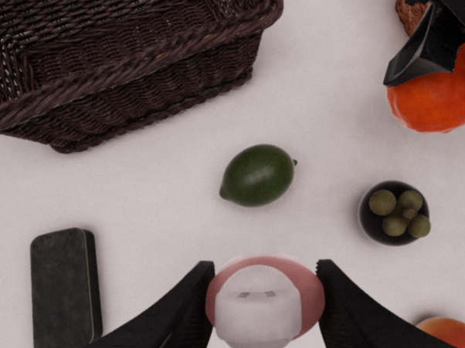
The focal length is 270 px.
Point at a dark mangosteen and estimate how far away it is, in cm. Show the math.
Pixel: (378, 212)
Opposite edges: (394, 179), (394, 246)
Apparent size = 246 - 179 = 67 px
Physical size: about 6.1 cm
Depth = focal length * physical size / apparent size = 270 * 6.1 / 67 = 24.6 cm
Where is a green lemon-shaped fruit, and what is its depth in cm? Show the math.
Pixel: (259, 166)
Opposite edges: (246, 207), (271, 144)
Apparent size = sqrt((271 - 246)^2 + (207 - 144)^2) = 68 px
Physical size: about 6.3 cm
Depth = focal length * physical size / apparent size = 270 * 6.3 / 68 = 25.0 cm
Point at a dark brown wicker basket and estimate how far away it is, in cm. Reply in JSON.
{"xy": [139, 91], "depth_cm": 25.2}
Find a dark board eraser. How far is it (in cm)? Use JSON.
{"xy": [68, 327], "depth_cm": 24.3}
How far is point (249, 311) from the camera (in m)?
0.076
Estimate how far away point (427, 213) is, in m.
0.242
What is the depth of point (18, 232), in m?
0.280
